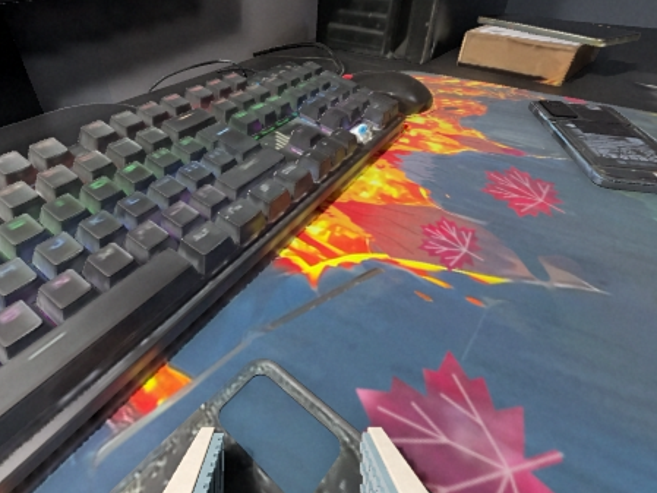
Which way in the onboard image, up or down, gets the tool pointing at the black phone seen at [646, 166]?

Up.

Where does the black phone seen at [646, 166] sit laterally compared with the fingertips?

25.9cm to the right.

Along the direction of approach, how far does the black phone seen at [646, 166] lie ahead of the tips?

14.4cm.

